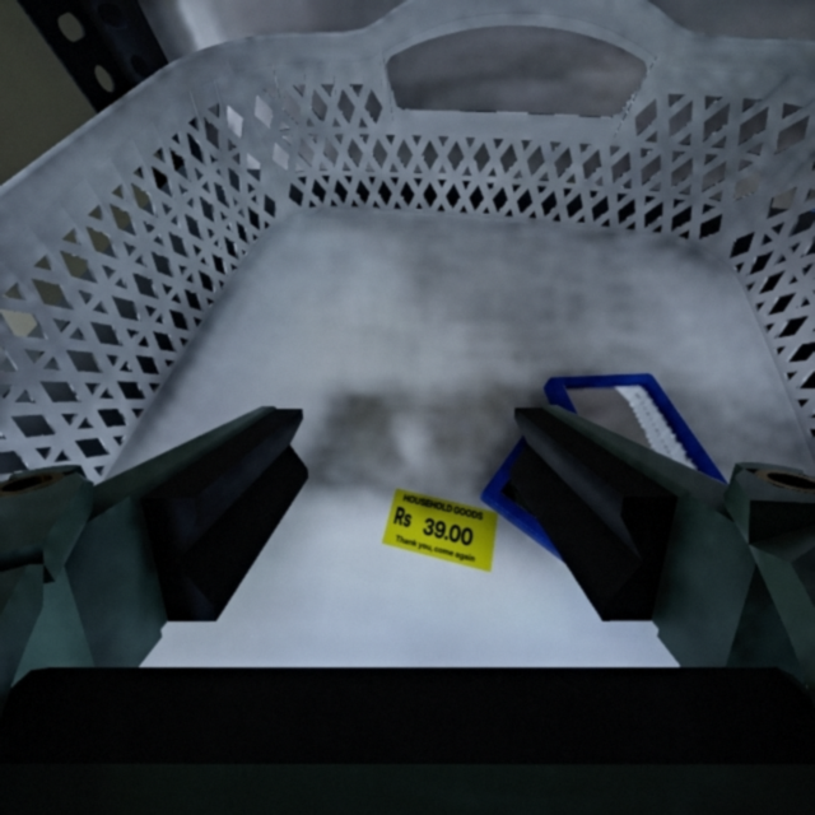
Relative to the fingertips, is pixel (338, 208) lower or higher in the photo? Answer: Pixel (338, 208) is higher in the photo.
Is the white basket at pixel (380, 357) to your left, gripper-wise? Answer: Yes.
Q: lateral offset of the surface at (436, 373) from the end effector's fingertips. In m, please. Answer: The left-right offset of the surface at (436, 373) with respect to the end effector is 0.011 m right.
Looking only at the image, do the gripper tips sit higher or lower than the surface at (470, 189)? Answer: The gripper tips are lower in the image.
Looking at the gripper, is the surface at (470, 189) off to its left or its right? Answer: Relative to the gripper, the surface at (470, 189) is on the right.
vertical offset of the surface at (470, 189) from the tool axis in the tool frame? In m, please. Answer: The TCP, moving up or down in the gripper's own frame to center on the surface at (470, 189), needs to go 0.099 m up.
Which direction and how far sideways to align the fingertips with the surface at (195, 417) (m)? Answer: For the fingers to line up with the surface at (195, 417), the hand should shift 0.084 m left.
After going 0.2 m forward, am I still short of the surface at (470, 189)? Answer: No.
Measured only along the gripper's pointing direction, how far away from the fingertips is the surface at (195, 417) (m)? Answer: Counting only the direction the gripper points, the surface at (195, 417) is ahead of the jaw tips by 0.030 m.
